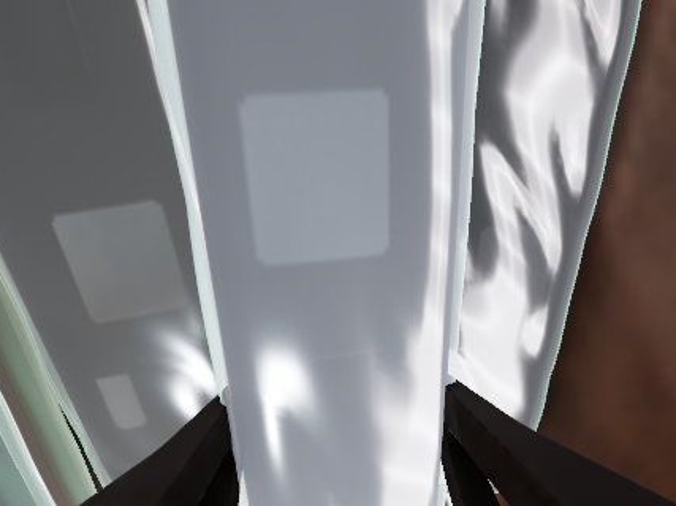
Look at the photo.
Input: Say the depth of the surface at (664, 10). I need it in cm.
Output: about 11.3 cm
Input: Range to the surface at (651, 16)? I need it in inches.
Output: about 4.6 in
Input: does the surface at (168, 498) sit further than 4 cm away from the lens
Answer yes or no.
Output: yes
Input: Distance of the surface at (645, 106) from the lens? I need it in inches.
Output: about 4.7 in
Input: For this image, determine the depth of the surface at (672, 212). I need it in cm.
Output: about 11.3 cm
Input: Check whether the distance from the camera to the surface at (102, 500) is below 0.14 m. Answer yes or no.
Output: yes
